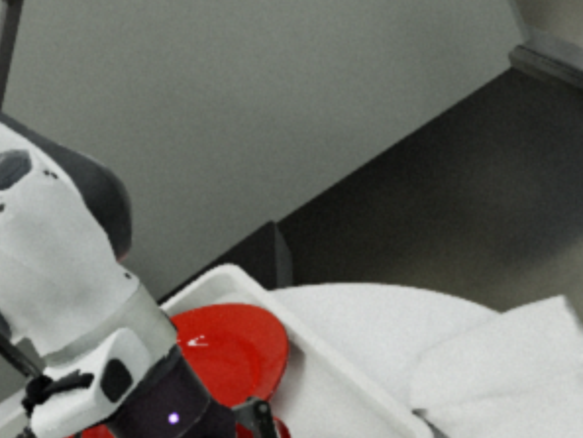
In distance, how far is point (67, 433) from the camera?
94.9cm

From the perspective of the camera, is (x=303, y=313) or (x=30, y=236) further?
(x=303, y=313)

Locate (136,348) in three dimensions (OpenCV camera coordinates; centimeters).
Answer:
(-10.6, 8.9, 97.5)

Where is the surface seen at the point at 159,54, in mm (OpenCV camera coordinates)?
(-265, -332, 2889)

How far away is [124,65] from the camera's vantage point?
2869 millimetres

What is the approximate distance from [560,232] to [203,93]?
0.798m

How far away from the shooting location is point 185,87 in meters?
2.935

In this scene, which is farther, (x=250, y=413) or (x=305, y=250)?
(x=305, y=250)

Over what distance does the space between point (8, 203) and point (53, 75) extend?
1.907 meters

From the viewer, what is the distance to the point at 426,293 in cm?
138.4

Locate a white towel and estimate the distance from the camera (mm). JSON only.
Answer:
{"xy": [554, 382], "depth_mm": 1180}

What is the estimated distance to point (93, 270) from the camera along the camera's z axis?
97.4cm

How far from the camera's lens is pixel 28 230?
954 millimetres

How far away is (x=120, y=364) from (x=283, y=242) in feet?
6.582

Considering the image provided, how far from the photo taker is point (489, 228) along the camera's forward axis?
2756 mm

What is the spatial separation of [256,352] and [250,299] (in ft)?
0.320

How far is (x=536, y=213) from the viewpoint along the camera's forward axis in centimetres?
272.9

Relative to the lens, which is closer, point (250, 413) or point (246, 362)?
point (250, 413)
